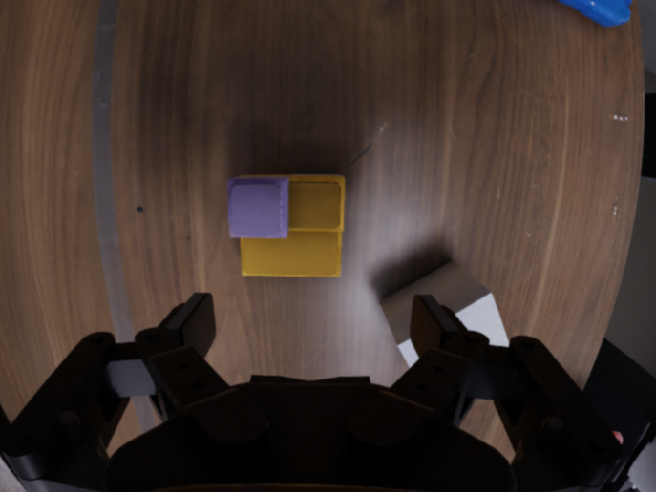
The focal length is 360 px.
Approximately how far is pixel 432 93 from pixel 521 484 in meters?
0.236

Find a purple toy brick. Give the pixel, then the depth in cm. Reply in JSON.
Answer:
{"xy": [265, 202], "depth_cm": 18.1}

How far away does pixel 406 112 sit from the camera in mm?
231

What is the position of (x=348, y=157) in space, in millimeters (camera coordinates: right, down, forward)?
(14, -60, 238)

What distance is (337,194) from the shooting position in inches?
7.91

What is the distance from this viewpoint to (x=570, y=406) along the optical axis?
6.7cm

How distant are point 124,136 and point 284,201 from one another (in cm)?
14.5

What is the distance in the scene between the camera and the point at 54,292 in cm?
25.4

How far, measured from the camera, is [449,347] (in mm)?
99

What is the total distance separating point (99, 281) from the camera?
0.832 ft

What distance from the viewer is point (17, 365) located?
0.275 meters

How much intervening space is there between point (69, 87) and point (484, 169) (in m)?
0.329

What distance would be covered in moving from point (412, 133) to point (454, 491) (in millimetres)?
225

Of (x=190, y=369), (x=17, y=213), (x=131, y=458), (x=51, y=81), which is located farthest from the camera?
(x=17, y=213)

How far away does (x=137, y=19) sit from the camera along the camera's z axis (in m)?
0.202

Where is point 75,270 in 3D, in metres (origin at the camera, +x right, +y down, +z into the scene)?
(-0.214, 0.020, 0.250)

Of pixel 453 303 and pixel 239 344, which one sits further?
pixel 239 344

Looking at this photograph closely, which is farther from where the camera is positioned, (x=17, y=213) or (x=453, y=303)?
(x=17, y=213)
